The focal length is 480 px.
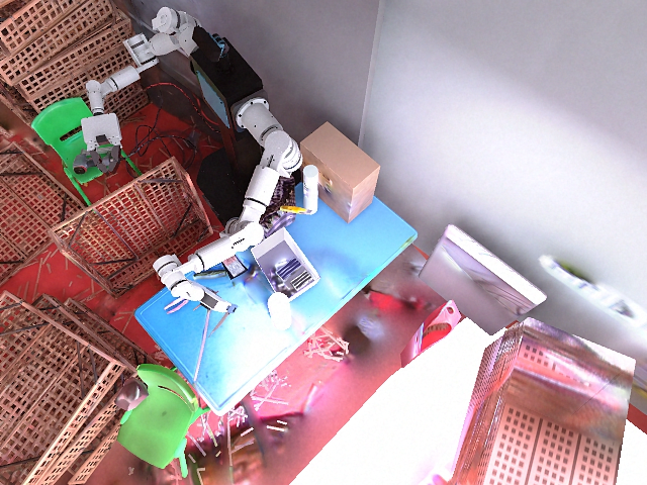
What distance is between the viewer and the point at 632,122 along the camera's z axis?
4.531ft

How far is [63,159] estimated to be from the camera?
8.836 ft

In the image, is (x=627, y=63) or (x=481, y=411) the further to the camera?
(x=481, y=411)

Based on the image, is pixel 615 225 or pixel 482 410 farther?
pixel 482 410

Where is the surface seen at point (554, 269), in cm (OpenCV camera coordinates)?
(101.1, 11.7, 210.6)

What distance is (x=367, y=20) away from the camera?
1714 millimetres

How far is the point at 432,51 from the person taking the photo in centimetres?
168.4

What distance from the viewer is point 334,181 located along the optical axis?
2.121 metres

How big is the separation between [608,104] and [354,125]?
1.106 m

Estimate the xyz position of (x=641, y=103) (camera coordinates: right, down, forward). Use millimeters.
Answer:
(875, -383, 1323)

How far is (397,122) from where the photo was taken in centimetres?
210.1

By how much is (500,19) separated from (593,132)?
1.482 ft

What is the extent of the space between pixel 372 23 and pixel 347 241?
3.183 ft

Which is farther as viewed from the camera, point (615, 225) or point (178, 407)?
point (178, 407)

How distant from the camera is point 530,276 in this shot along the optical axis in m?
2.267

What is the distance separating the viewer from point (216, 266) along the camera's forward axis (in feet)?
7.291

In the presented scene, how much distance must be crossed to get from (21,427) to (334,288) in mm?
1570
